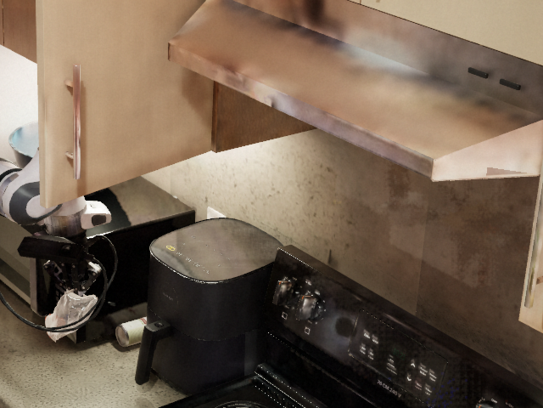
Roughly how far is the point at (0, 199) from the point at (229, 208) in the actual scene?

~0.66 m

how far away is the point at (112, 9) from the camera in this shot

~2.09 m

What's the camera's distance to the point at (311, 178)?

~2.62 m

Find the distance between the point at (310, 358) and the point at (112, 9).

~0.87 m

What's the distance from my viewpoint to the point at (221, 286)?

~2.55 m

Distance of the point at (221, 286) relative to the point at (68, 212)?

~0.35 m

